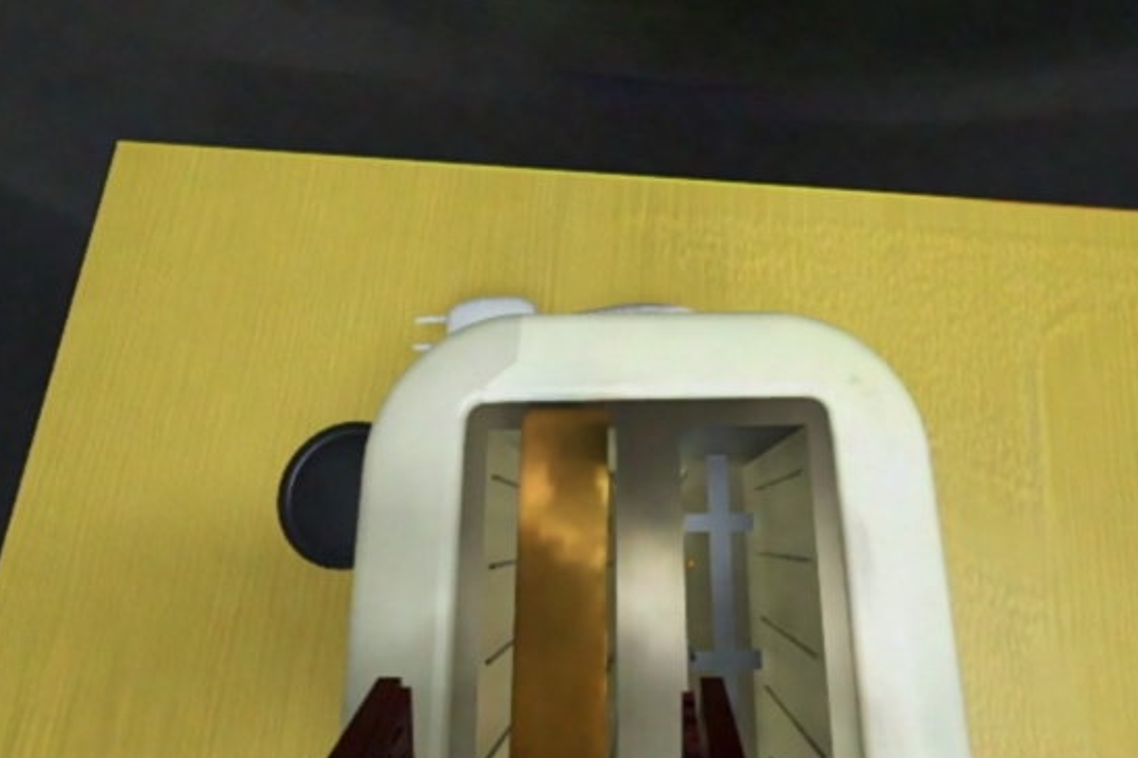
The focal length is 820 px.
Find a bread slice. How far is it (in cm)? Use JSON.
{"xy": [561, 570], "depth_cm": 14.8}
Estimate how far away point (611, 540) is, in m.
0.29
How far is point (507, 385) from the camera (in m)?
0.18
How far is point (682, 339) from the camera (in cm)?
18.6
